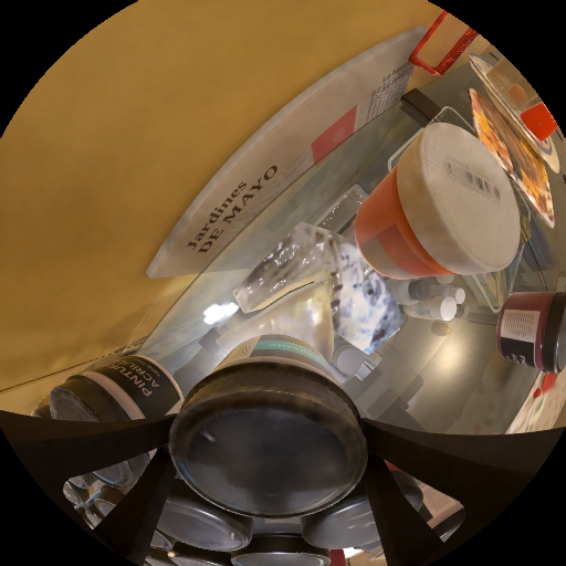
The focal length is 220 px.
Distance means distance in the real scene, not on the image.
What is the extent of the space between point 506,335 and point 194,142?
0.261m

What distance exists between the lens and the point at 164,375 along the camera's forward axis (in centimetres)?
12.2

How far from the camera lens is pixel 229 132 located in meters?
0.083

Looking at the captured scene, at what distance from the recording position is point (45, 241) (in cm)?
4.2

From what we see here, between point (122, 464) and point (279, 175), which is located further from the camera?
point (279, 175)

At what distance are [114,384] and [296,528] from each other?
142 mm

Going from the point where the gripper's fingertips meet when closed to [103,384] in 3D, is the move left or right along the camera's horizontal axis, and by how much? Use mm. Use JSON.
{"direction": "left", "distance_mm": 88}

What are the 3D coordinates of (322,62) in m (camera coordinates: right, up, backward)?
(0.021, 0.118, -0.073)

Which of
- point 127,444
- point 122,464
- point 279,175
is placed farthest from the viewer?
point 279,175

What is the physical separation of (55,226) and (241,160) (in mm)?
92

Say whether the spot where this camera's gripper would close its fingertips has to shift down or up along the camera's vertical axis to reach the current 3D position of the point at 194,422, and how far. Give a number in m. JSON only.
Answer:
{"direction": "up", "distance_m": 0.017}

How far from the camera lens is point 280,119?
0.094m

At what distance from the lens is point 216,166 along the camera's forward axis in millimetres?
98

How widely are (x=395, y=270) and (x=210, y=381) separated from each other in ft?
0.339

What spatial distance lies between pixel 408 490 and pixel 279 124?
197mm

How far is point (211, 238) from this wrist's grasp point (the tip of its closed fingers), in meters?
0.125

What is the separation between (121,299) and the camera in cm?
11.2

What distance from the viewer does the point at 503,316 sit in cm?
12.5

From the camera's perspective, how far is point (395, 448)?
0.041 meters

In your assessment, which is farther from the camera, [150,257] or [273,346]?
[150,257]

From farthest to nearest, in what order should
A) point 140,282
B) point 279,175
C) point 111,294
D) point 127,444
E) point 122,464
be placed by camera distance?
point 279,175
point 140,282
point 111,294
point 122,464
point 127,444

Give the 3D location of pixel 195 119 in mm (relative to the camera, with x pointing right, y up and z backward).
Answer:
(-34, 62, -63)

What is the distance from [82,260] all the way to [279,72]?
0.119 meters

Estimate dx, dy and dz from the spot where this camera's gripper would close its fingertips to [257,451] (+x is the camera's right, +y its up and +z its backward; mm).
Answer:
(-2, 9, 19)

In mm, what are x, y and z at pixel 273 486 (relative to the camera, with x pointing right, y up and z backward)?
(-3, -67, -50)

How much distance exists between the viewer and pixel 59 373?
0.084 m
